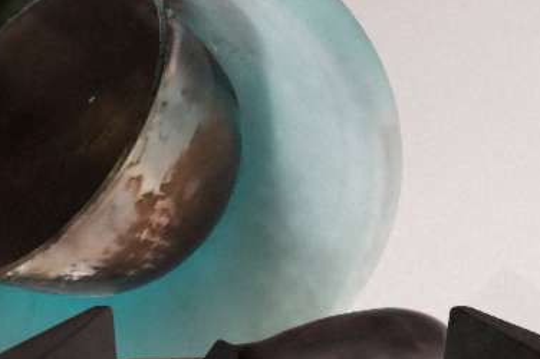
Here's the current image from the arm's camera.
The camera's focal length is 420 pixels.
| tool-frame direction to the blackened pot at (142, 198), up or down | down |
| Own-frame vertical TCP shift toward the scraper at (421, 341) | down |
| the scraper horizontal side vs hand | right |
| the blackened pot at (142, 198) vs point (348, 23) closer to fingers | point (348, 23) |
